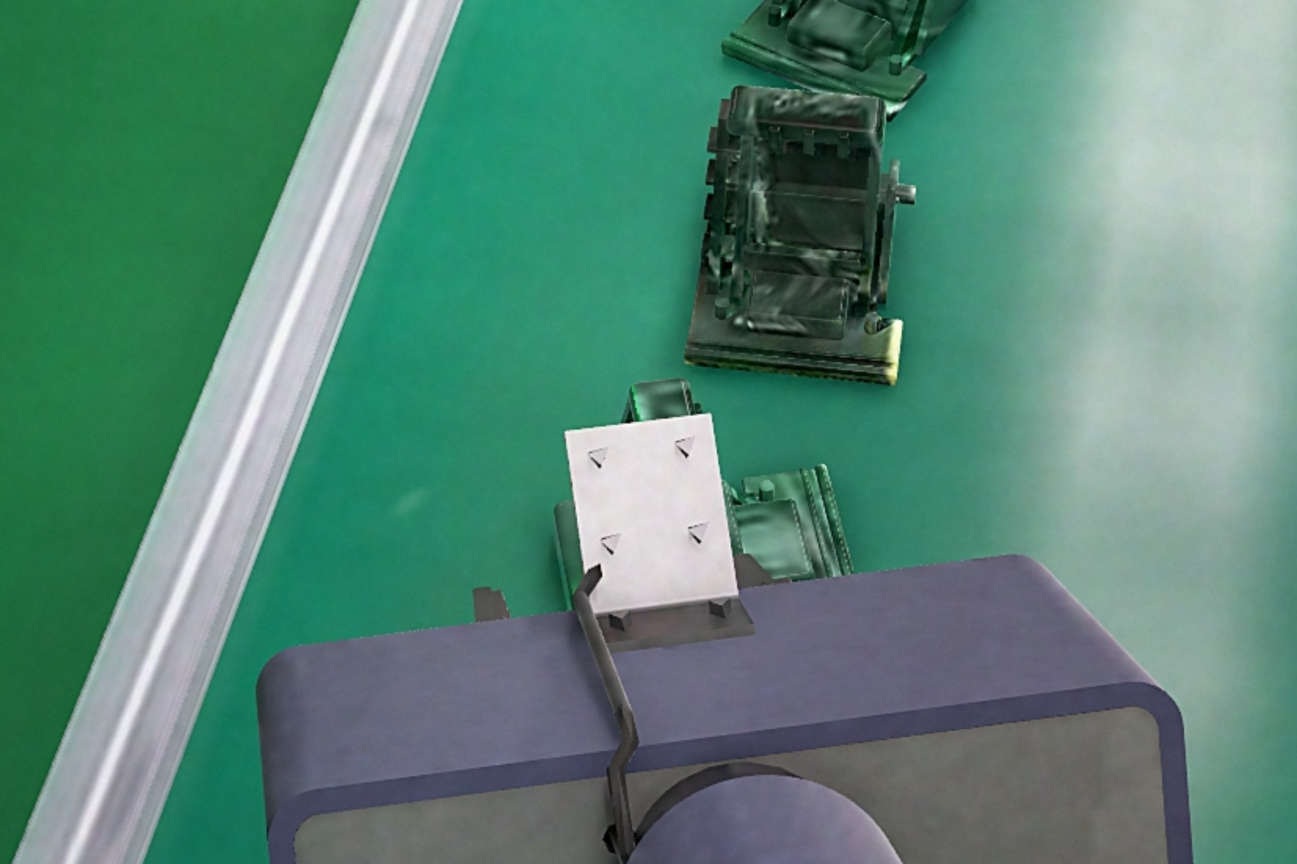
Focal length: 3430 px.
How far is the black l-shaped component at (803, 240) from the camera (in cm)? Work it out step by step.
Physical size ≈ 7.4 cm
Opposite edges: (790, 374), (818, 92)
Size in pixels = √((818 − 790)² + (374 − 92)²) = 283 px
Distance = focal length × physical size / size in pixels = 3430 × 7.4 / 283 = 89.7 cm
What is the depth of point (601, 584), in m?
0.62
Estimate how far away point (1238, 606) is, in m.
0.85
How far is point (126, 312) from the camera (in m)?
0.93
